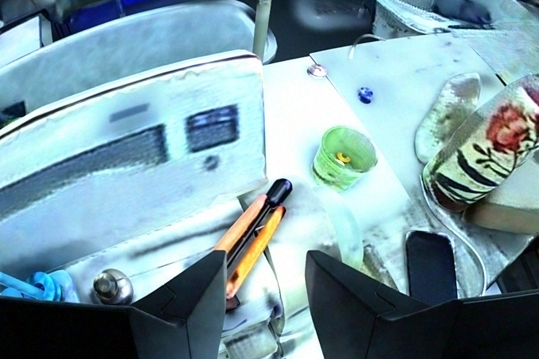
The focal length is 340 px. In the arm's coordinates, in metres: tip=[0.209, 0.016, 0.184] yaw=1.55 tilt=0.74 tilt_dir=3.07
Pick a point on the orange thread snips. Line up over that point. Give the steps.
Orange thread snips: at (248, 217)
Where the gripper would land: (248, 306)
Offset right in the picture ≈ -0.001 m
Offset up in the picture ≈ 0.050 m
Picture right, in the arm's axes = (cos(yaw), sin(yaw)) = (cos(1.55), sin(1.55)) = (0.021, 1.000)
Picture up, in the arm's axes = (-sin(yaw), cos(yaw)) = (-1.000, 0.021)
Move = offset right · picture right + offset up · picture up = -0.001 · (0.021, 1.000) + 0.050 · (-1.000, 0.021) = (-0.050, 0.000) m
New position = tip + move = (0.209, 0.016) + (-0.050, 0.000) = (0.159, 0.016) m
Length of the move = √((-0.050)² + 0.000²) = 0.050 m
Lined up to begin with (within 0.02 m)? 0.050 ≥ 0.02, so no
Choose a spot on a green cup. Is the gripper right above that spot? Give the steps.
Green cup: at (334, 140)
Where the gripper would land: (248, 306)
Offset right in the picture ≈ 0.131 m
Offset up in the picture ≈ 0.254 m
Picture right, in the arm's axes = (cos(yaw), sin(yaw)) = (cos(1.55), sin(1.55)) = (0.021, 1.000)
Picture up, in the arm's axes = (-sin(yaw), cos(yaw)) = (-1.000, 0.021)
Move = offset right · picture right + offset up · picture up = 0.131 · (0.021, 1.000) + 0.254 · (-1.000, 0.021) = (-0.251, 0.136) m
New position = tip + move = (0.209, 0.016) + (-0.251, 0.136) = (-0.042, 0.152) m
Length of the move = √((-0.251)² + 0.136²) = 0.285 m
Lined up (within 0.02 m)? 0.285 ≥ 0.02, so no
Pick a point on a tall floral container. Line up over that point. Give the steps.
Tall floral container: at (511, 126)
Where the gripper would land: (248, 306)
Offset right in the picture ≈ 0.290 m
Offset up in the picture ≈ 0.181 m
Picture right, in the arm's axes = (cos(yaw), sin(yaw)) = (cos(1.55), sin(1.55)) = (0.021, 1.000)
Picture up, in the arm's axes = (-sin(yaw), cos(yaw)) = (-1.000, 0.021)
Move = offset right · picture right + offset up · picture up = 0.290 · (0.021, 1.000) + 0.181 · (-1.000, 0.021) = (-0.175, 0.294) m
New position = tip + move = (0.209, 0.016) + (-0.175, 0.294) = (0.034, 0.310) m
Length of the move = √((-0.175)² + 0.294²) = 0.342 m
Lined up to begin with (within 0.02 m)? 0.342 ≥ 0.02, so no
